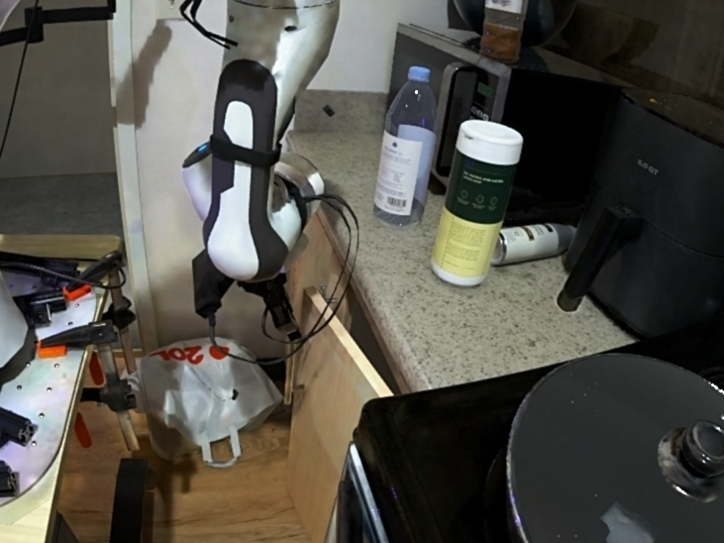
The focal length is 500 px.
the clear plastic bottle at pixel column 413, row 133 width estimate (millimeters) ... 80
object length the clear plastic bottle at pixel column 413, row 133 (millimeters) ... 233
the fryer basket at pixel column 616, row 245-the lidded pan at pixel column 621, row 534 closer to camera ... lidded pan
